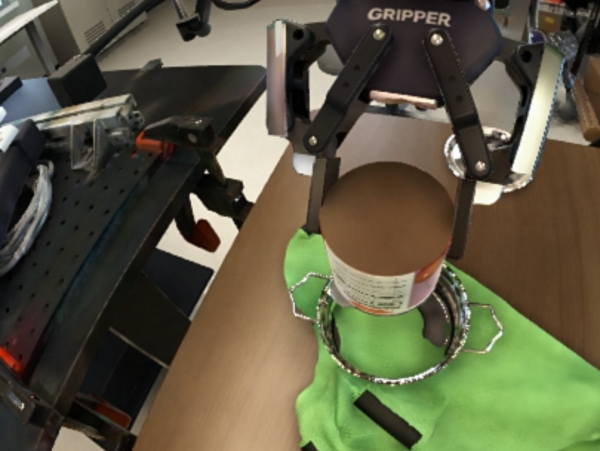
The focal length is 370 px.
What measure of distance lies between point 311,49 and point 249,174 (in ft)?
4.28

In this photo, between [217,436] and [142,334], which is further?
[142,334]

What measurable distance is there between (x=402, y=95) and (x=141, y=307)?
375 mm

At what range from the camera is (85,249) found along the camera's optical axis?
0.935 feet

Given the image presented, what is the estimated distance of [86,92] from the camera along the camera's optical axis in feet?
1.34

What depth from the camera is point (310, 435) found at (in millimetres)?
214

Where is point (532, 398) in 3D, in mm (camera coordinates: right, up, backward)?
(143, -116, -186)

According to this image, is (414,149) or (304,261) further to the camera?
(414,149)

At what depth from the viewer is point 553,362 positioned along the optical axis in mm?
205

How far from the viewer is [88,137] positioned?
1.147ft

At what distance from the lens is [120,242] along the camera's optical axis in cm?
29.8

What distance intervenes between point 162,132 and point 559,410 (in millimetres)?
395

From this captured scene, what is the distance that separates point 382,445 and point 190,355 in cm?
15.7

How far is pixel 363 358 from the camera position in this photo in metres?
0.24

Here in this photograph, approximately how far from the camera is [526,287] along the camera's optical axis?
0.25 metres

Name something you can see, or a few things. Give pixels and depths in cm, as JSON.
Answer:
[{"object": "steel pot", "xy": [457, 313], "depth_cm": 23.3}, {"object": "cherry can", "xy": [408, 232], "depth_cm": 15.9}]

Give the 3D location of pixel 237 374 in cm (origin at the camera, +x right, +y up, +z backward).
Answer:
(-4.8, -11.0, -25.7)

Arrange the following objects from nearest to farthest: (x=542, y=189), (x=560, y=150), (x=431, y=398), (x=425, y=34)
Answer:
1. (x=425, y=34)
2. (x=431, y=398)
3. (x=542, y=189)
4. (x=560, y=150)
